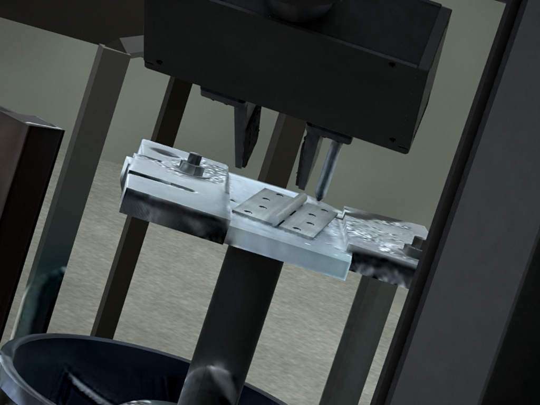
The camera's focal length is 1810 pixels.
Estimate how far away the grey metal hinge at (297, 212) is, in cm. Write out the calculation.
Physical size ≈ 5.7 cm
Edges: (251, 196), (329, 223)
Size in pixels = sqrt((329 - 251)^2 + (223 - 196)^2) = 83 px
Distance from the camera = focal length * physical size / size in pixels = 1810 * 5.7 / 83 = 124.3 cm
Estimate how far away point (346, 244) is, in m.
1.192
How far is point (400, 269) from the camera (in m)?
1.183
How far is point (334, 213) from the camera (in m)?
1.296
